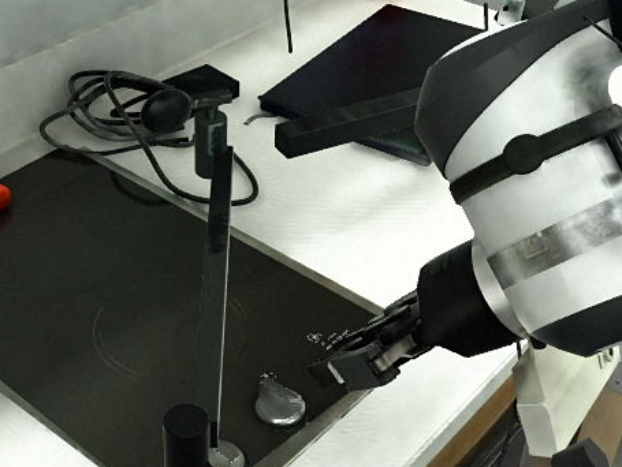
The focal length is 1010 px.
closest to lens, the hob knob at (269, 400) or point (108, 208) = hob knob at (269, 400)
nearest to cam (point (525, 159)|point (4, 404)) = point (525, 159)
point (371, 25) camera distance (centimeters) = 143
